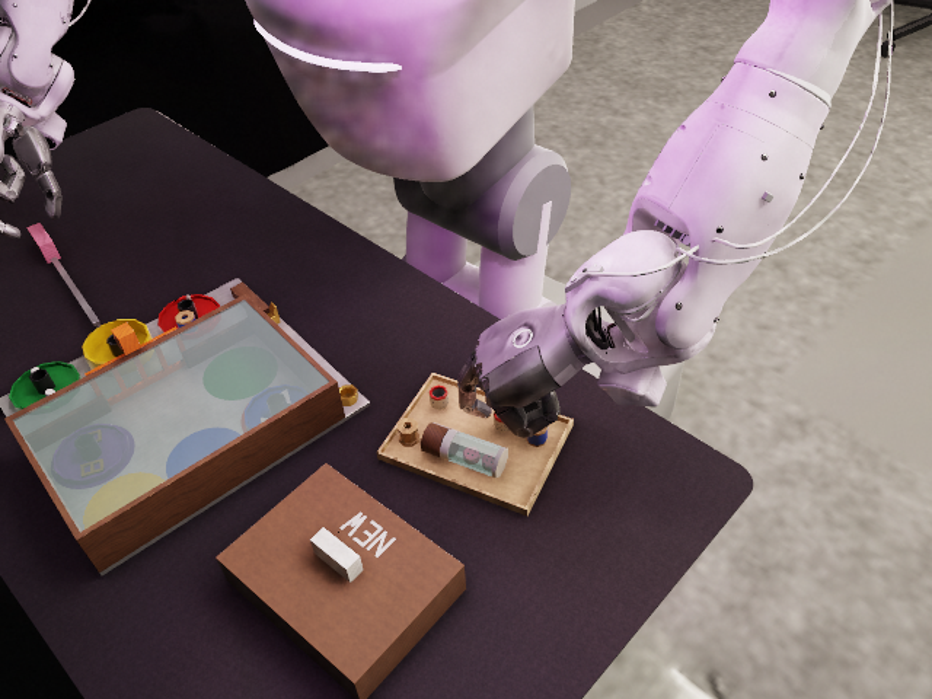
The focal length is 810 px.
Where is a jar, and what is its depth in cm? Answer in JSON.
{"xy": [491, 457], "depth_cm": 78.9}
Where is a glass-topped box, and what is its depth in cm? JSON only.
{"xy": [109, 428], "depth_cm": 79.8}
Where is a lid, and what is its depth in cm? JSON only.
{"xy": [334, 555], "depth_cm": 68.5}
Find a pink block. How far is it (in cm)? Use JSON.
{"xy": [37, 229], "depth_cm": 110.2}
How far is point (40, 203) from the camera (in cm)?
120.0
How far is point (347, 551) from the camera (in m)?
0.687
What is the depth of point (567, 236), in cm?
227.1
